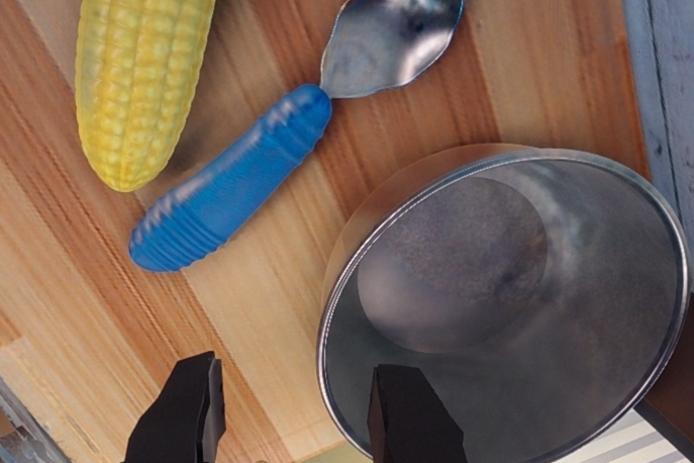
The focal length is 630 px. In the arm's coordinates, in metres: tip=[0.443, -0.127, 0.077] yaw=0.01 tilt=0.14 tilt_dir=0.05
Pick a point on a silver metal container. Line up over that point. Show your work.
Silver metal container: pixel (498, 249)
Going straight down, the gripper lands at: (276, 281)
Gap right in the picture: about 0.081 m
Gap up in the picture: about 0.008 m
Picture right, in the arm's axes = (cos(yaw), sin(yaw)) = (cos(0.01), sin(0.01)) = (1.000, 0.010)
Picture up, in the arm's axes = (-sin(yaw), cos(yaw)) = (-0.010, 1.000)
Move = gap right * picture right + gap up * picture up = 0.081 * (1.000, 0.010) + 0.008 * (-0.010, 1.000) = (0.081, 0.009) m
New position = tip + move = (0.443, -0.127) + (0.081, 0.009) = (0.524, -0.118) m
Length of the move = sqrt(0.081^2 + 0.009^2) = 0.081 m
Lined up before the move (within 0.02 m)? 0.081 >= 0.02, so no
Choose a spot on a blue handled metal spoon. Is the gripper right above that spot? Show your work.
Blue handled metal spoon: pixel (181, 226)
Going straight down, the gripper lands at: (276, 281)
Gap right in the picture: about -0.031 m
Gap up in the picture: about 0.029 m
Picture right, in the arm's axes = (cos(yaw), sin(yaw)) = (cos(0.01), sin(0.01)) = (1.000, 0.010)
Picture up, in the arm's axes = (-sin(yaw), cos(yaw)) = (-0.010, 1.000)
Move = gap right * picture right + gap up * picture up = -0.031 * (1.000, 0.010) + 0.029 * (-0.010, 1.000) = (-0.031, 0.029) m
New position = tip + move = (0.443, -0.127) + (-0.031, 0.029) = (0.412, -0.098) m
Length of the move = sqrt((-0.031)^2 + 0.029^2) = 0.042 m
Lined up (within 0.02 m)? 0.042 >= 0.02, so no
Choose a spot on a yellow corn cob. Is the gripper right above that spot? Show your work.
Yellow corn cob: pixel (144, 54)
Going straight down, the gripper lands at: (276, 281)
Gap right in the picture: about -0.034 m
Gap up in the picture: about 0.082 m
Picture right, in the arm's axes = (cos(yaw), sin(yaw)) = (cos(0.01), sin(0.01)) = (1.000, 0.010)
Picture up, in the arm's axes = (-sin(yaw), cos(yaw)) = (-0.010, 1.000)
Move = gap right * picture right + gap up * picture up = -0.034 * (1.000, 0.010) + 0.082 * (-0.010, 1.000) = (-0.035, 0.082) m
New position = tip + move = (0.443, -0.127) + (-0.035, 0.082) = (0.408, -0.045) m
Length of the move = sqrt((-0.035)^2 + 0.082^2) = 0.089 m
Lined up (within 0.02 m)? 0.089 >= 0.02, so no
